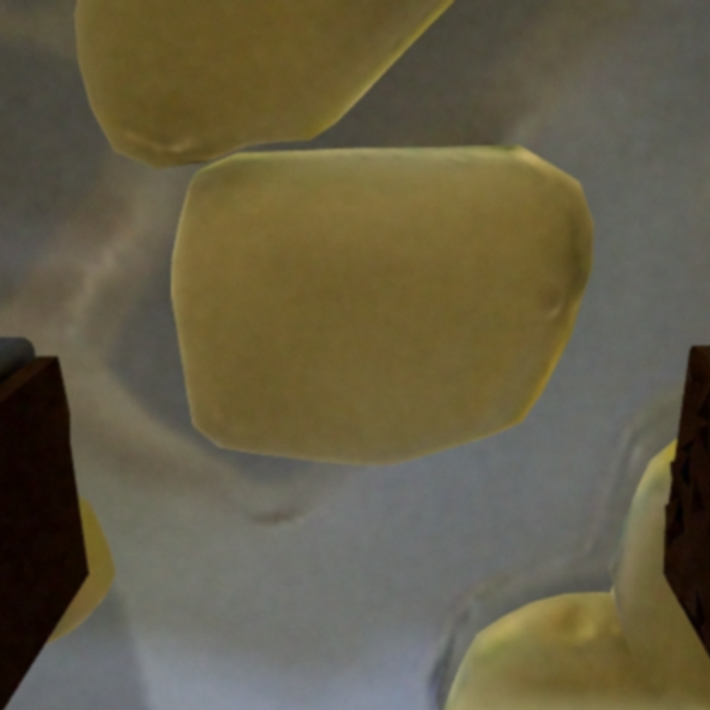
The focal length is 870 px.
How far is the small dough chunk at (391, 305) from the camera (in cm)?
9.4
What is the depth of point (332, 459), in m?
0.102
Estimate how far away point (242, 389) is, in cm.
9.5
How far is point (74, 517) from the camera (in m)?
0.088
